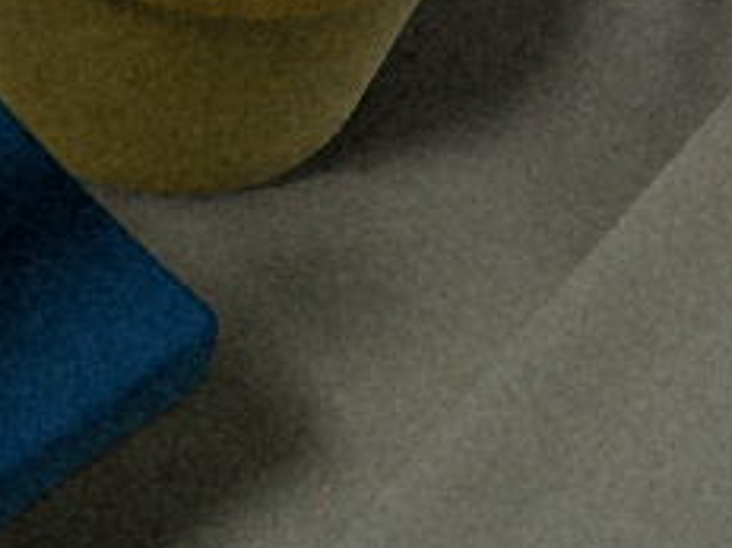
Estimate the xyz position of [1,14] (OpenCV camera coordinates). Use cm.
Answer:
(-6.7, -4.8, 40.1)

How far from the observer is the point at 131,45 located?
38.8 centimetres

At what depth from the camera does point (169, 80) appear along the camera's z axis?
1.302ft

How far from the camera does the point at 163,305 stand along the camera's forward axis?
331mm

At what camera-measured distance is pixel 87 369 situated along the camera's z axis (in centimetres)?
32.3

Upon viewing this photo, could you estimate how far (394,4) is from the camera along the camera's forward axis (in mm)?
400

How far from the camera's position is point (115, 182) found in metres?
0.434

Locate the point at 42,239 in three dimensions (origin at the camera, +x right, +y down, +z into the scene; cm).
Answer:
(-4.9, -0.5, 33.2)

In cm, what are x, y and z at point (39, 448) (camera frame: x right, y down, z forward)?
(-4.7, 2.5, 31.6)

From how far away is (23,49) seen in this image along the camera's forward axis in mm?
405

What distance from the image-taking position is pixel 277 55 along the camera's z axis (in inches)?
15.47

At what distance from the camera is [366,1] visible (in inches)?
14.92
